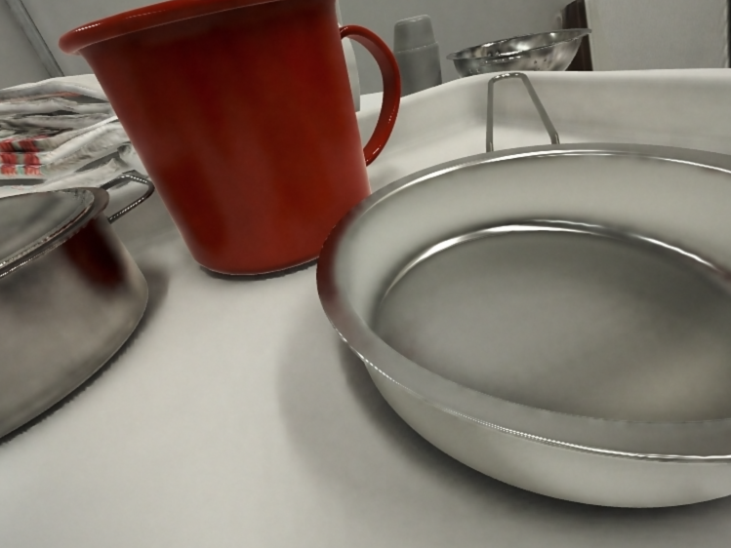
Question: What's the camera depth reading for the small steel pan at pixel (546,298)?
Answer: 9.5 centimeters

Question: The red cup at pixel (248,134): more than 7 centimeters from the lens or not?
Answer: Yes

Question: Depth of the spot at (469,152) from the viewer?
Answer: 20.3 centimeters

